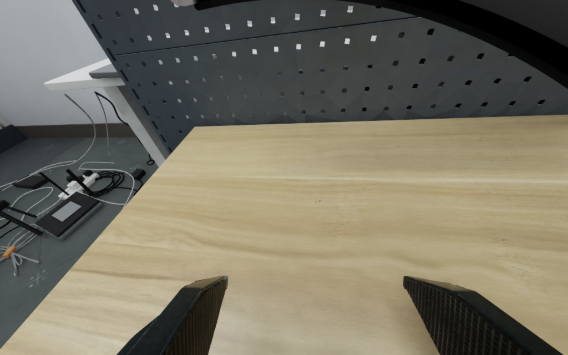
Query: How much distance separates the camera from the point at (x=257, y=249)? Answer in cm. Leave out the unit.
Result: 15.5
Query: At what distance from the camera does the router @ (x=65, y=217) appear? Answer in cm. Leave out the unit.
Result: 107.1
Query: How much distance separates the camera from the point at (x=248, y=347)? Answer in cm. Leave out the unit.
Result: 11.3
